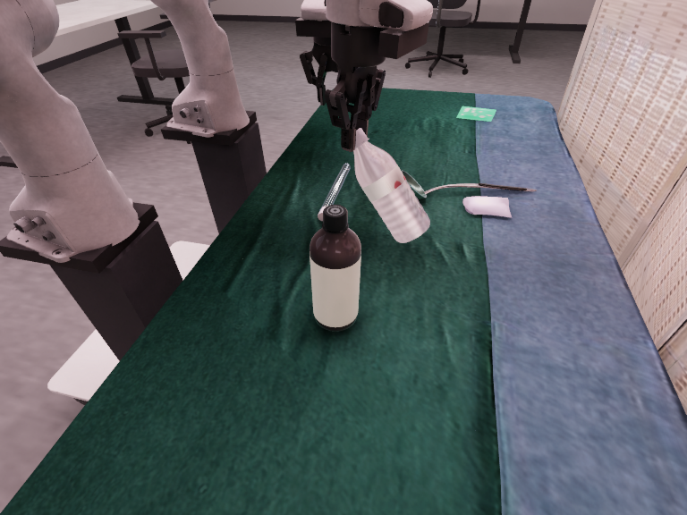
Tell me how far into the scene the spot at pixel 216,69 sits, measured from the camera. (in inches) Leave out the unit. 36.5
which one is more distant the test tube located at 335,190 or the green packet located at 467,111 green packet
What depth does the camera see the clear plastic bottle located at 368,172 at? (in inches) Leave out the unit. 23.0
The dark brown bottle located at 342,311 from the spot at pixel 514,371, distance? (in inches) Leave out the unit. 9.3
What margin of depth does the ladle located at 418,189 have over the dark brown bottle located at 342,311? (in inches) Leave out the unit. 12.1
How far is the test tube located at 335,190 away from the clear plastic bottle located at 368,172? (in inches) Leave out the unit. 8.4
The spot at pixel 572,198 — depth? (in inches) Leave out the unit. 31.0
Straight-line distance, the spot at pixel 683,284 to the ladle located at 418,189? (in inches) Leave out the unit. 18.3
